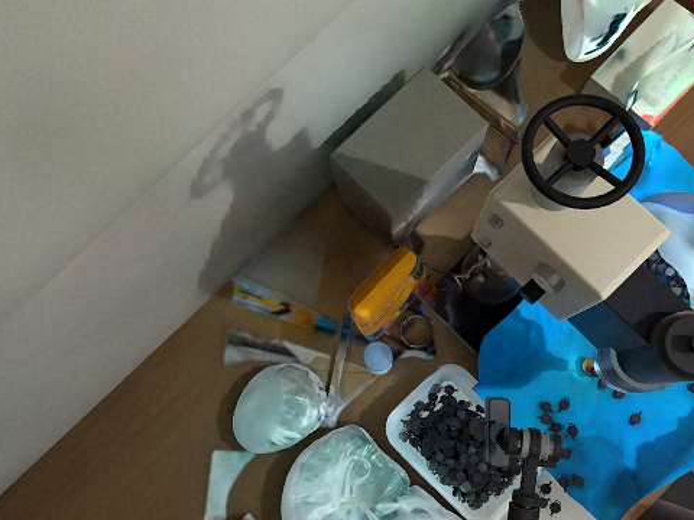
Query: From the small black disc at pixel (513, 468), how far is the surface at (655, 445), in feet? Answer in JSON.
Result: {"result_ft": 1.1}
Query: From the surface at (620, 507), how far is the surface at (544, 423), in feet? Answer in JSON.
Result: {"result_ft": 0.8}
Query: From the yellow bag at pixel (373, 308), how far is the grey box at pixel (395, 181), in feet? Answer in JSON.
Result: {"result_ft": 1.0}
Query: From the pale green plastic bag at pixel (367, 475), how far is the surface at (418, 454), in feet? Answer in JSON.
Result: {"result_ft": 0.5}
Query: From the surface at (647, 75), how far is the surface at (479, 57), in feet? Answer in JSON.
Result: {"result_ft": 1.3}
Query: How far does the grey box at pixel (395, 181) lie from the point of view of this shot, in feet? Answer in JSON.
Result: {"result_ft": 5.3}
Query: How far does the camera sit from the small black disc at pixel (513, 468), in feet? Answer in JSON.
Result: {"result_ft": 5.8}
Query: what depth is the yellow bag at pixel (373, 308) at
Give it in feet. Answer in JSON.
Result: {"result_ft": 5.5}
